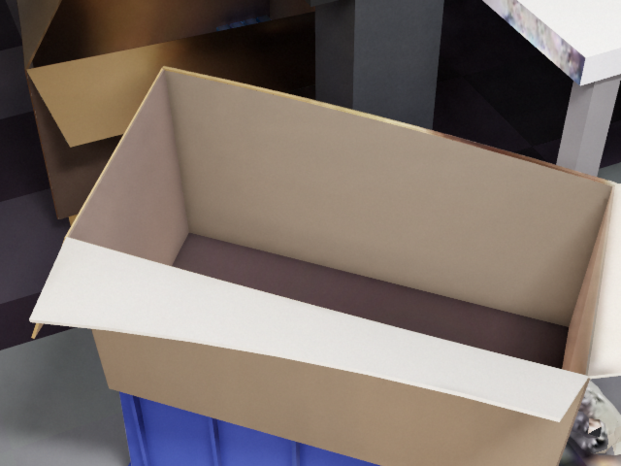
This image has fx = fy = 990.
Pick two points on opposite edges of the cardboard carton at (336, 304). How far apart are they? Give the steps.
Physical size ≈ 42.9 cm
Opposite edges: (298, 441), (389, 118)
Size in the image = √((389 − 298)² + (441 − 118)²) = 336 px
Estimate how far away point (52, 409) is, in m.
1.692
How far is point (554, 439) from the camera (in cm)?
107.4
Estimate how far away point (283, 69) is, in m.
1.798
